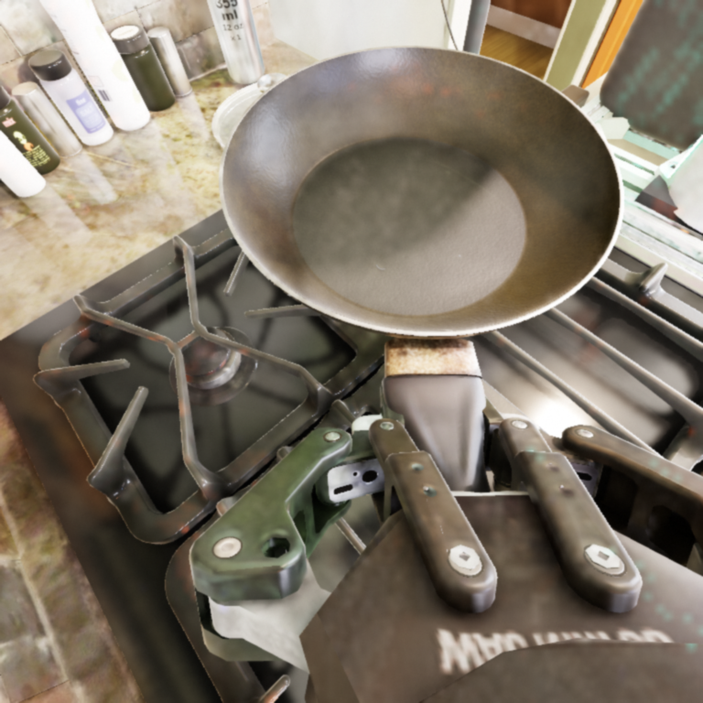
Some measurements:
1. Please report the left/right offset of the grate at (680,450) from the gripper. (in metres)
right by 0.204 metres
2. If the end effector travels 0.1 metres straight along where it's pointed, does it stop short of the grate at (680,450)? (Y/N)
N
